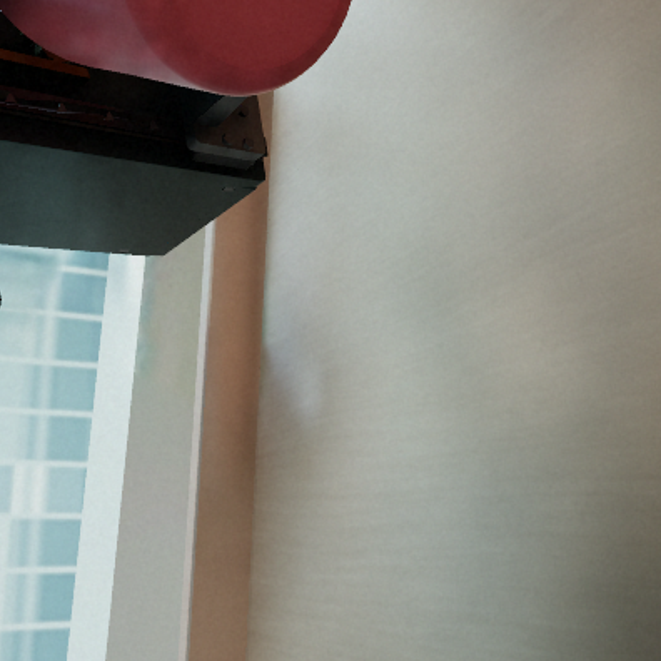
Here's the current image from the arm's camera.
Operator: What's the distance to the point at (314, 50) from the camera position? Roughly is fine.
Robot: 21 centimeters
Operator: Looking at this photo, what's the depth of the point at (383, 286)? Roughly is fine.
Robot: 83 centimeters
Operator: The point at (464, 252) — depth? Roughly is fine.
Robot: 70 centimeters
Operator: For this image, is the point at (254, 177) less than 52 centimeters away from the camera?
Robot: yes
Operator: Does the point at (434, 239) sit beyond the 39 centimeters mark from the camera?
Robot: yes
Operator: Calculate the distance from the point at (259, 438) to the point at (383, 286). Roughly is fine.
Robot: 34 centimeters
